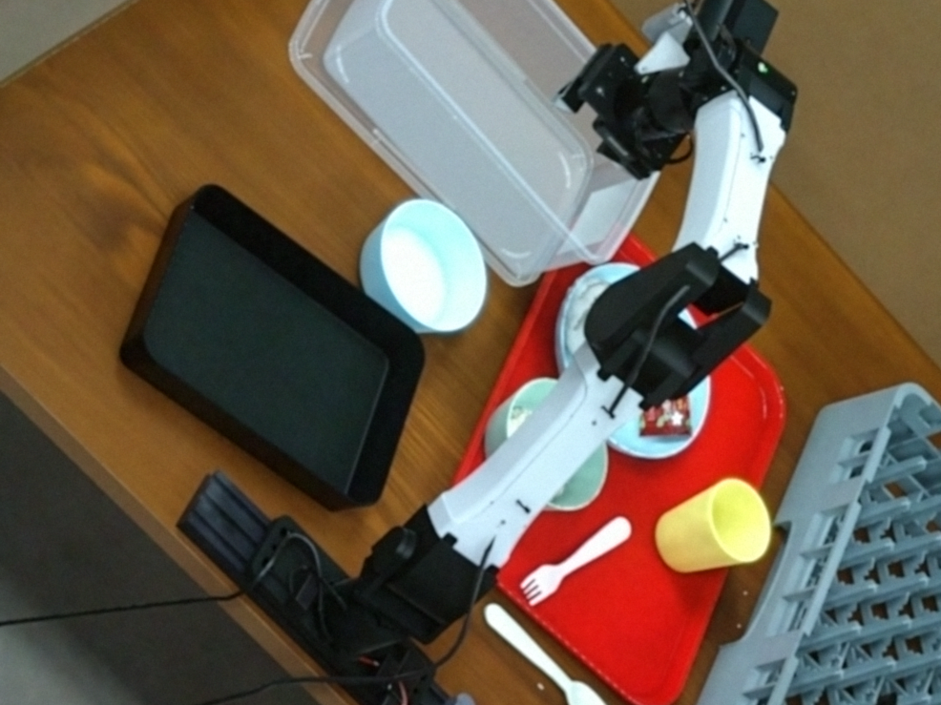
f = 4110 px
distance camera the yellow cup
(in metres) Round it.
3.7
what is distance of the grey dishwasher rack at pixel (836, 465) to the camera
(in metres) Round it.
3.9
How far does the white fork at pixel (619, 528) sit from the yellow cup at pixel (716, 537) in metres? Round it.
0.1
